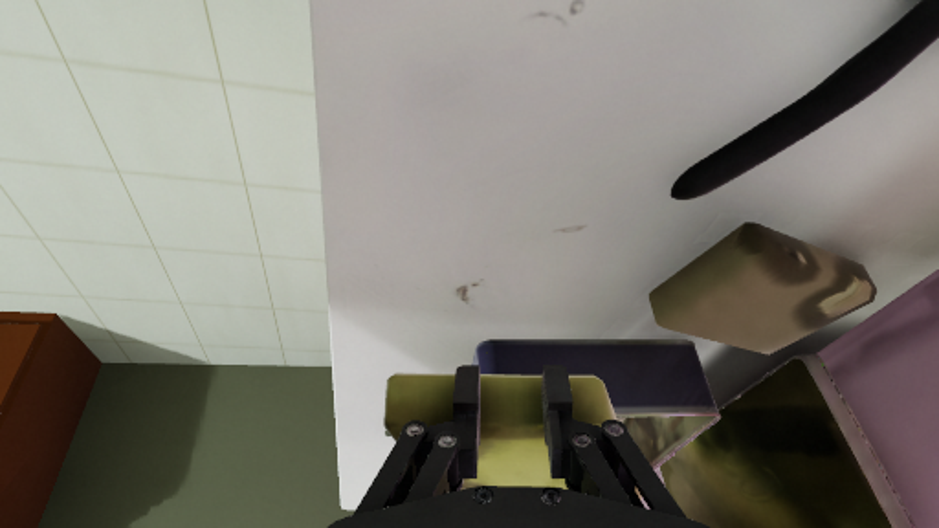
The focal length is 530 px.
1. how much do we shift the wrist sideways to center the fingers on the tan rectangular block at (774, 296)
4.9 inches right
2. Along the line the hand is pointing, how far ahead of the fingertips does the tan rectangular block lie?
3.1 inches
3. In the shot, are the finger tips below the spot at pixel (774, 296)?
yes
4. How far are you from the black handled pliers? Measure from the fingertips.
5.9 inches
